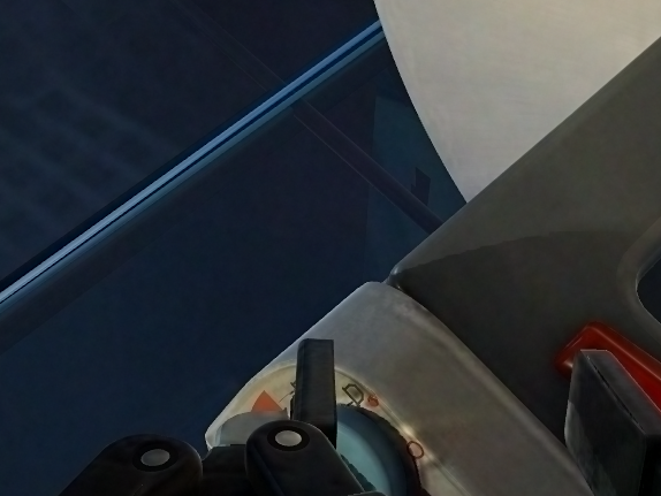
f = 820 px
the spot at (306, 369) depth value (cm) ... 15
the spot at (511, 59) depth value (cm) ... 61
the spot at (468, 212) depth value (cm) ... 27
